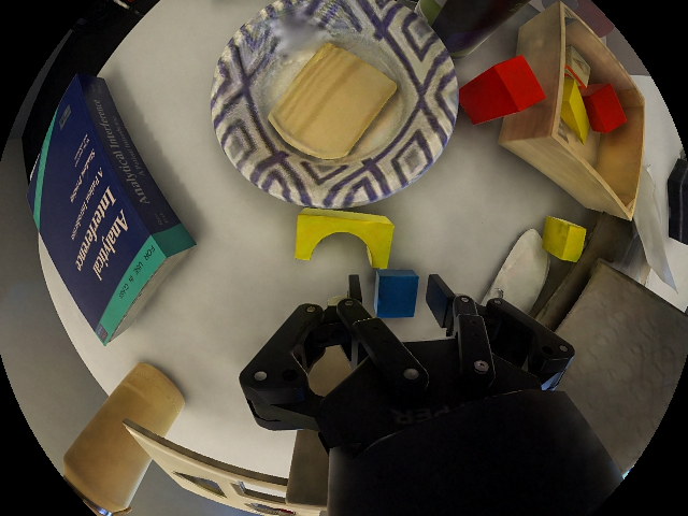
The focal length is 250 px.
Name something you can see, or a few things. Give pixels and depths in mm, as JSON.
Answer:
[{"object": "yellow block", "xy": [305, 239], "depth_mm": 147}, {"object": "book", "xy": [98, 217], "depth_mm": 130}, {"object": "small wooden box", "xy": [606, 180], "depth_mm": 127}, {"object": "wooden shape sorter cube", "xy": [300, 483], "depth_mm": 85}, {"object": "blue block", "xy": [398, 298], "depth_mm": 170}]

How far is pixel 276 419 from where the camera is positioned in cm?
7.4

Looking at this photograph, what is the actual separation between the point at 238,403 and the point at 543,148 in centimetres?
38.7

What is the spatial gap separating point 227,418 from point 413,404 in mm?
324

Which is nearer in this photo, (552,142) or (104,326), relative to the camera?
(552,142)

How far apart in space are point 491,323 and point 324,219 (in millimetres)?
112

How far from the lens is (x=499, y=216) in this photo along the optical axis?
0.17 m

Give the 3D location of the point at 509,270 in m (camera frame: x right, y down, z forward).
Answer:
(0.142, 0.011, 0.178)

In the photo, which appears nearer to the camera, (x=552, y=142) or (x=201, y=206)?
(x=552, y=142)

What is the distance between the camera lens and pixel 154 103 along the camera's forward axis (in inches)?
5.54

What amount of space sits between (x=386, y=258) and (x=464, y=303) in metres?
0.06

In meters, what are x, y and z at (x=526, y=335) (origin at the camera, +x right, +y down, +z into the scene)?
(0.086, 0.037, 0.090)

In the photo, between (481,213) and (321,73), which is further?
(481,213)

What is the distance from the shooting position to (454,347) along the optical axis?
0.09 metres

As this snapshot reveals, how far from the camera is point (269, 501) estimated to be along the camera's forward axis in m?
0.10

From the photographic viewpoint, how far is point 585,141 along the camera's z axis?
13.5cm

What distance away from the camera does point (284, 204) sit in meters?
0.17

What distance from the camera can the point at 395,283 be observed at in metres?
0.17
